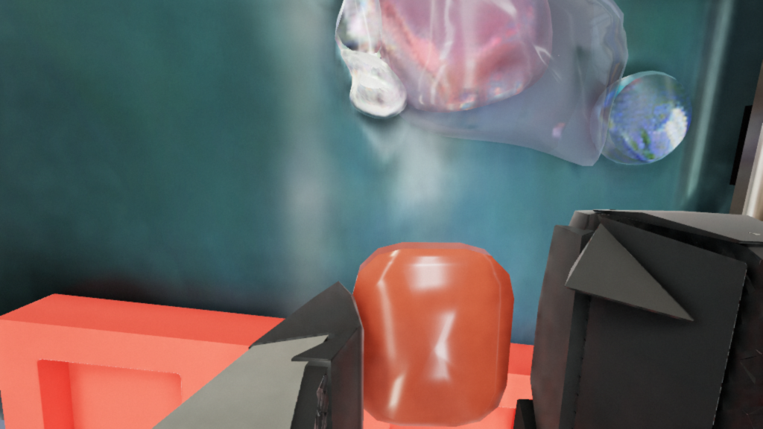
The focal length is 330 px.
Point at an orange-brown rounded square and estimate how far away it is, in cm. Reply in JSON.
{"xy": [431, 304], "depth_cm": 6.5}
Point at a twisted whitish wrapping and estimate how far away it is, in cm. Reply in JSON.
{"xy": [363, 25], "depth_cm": 11.4}
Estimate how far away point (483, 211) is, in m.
0.13
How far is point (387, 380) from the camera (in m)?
0.07
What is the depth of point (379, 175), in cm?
13.1
